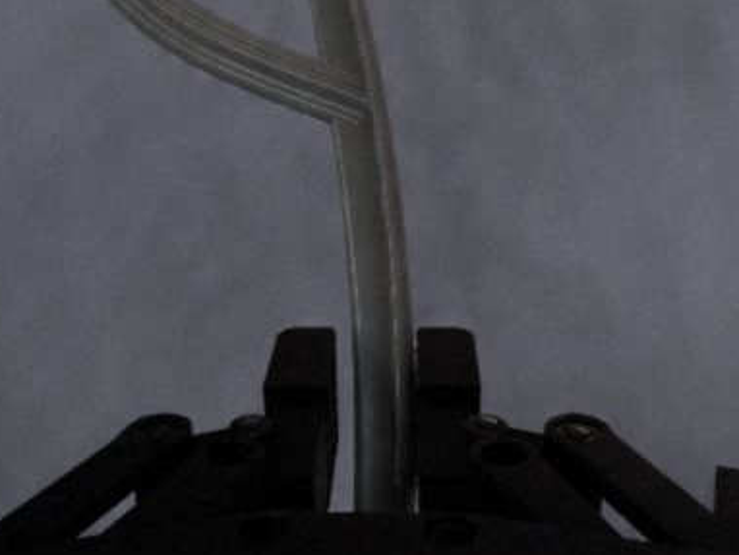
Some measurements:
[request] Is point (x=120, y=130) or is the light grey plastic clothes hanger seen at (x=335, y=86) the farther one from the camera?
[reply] point (x=120, y=130)
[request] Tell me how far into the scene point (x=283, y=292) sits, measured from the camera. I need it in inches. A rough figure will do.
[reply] 10
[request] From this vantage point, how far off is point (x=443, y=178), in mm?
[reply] 247
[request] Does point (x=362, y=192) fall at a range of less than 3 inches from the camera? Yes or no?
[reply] No
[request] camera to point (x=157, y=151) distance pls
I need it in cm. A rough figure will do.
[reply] 30
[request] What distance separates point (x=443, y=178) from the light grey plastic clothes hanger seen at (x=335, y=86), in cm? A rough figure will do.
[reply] 10
